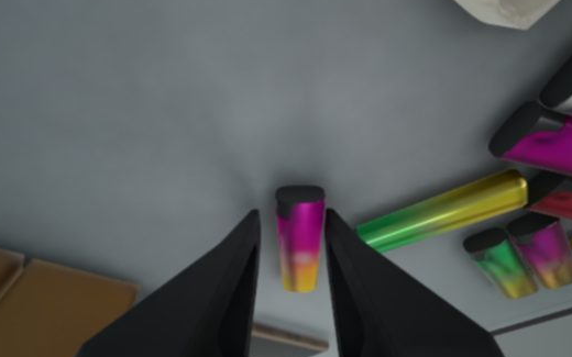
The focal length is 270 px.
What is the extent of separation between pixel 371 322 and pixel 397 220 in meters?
0.071

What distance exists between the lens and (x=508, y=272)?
0.464 ft

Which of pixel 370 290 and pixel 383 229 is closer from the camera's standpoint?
pixel 370 290

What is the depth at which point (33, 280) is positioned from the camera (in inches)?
5.75

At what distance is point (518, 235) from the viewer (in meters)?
0.121

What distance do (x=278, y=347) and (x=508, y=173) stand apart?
0.711 feet

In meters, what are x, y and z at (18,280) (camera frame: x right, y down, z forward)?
(-0.136, 0.053, 0.143)

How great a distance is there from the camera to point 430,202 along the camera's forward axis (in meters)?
0.113

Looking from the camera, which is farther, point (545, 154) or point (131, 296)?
point (131, 296)

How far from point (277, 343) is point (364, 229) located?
15.4 centimetres

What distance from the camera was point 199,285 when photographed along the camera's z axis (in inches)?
2.47

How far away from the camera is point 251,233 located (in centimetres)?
9.7

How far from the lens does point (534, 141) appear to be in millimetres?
84

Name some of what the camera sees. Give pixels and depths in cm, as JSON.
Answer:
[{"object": "black smartphone", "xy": [266, 347], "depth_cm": 22.5}]

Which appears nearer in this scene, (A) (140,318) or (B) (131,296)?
(A) (140,318)

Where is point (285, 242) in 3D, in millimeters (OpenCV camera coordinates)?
(0, 31, 124)

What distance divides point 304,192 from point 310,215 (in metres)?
0.010

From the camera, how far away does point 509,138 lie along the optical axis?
0.087 meters
